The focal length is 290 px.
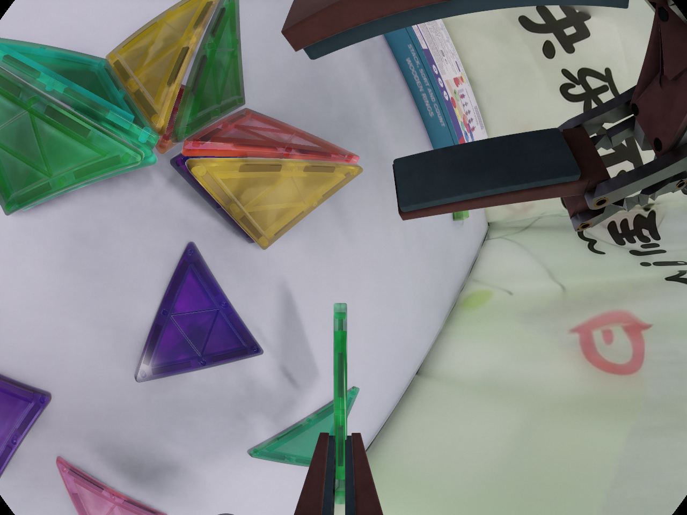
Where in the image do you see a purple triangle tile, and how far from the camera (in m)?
(176, 331), 0.115 m

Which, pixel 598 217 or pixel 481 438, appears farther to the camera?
pixel 481 438

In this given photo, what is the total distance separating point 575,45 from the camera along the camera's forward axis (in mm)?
238

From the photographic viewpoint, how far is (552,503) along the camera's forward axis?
0.12m

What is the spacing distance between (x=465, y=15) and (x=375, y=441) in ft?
1.93

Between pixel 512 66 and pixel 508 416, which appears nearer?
pixel 508 416

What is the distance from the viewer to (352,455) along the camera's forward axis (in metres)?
0.10

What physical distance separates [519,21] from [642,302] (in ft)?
1.37

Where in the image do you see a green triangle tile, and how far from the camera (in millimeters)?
(89,81), 61 millimeters

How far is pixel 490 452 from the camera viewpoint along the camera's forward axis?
0.593 ft

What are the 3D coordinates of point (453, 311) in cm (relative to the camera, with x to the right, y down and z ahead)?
(14.6, 7.2, 35.9)

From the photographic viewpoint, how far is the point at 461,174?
0.261 ft

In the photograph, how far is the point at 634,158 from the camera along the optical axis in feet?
0.88

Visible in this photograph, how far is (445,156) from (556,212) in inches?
18.25

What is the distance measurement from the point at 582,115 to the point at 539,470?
0.24 metres

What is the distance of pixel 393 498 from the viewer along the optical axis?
0.18 m

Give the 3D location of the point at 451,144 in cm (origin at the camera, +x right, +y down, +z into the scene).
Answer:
(13.0, -13.7, 31.3)

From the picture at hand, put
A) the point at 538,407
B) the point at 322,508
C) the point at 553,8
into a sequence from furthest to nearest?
the point at 553,8 > the point at 538,407 > the point at 322,508

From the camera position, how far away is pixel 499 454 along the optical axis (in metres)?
0.17
